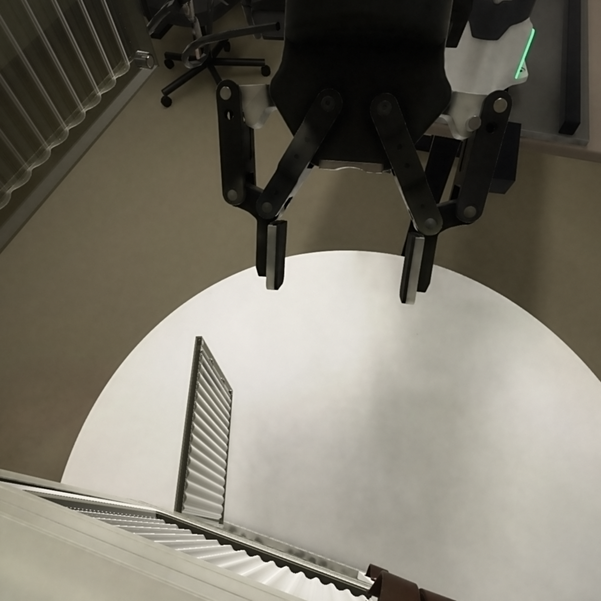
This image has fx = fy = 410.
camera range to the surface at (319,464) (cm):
65.0
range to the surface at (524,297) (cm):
159.8
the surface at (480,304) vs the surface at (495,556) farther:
surface at (480,304)
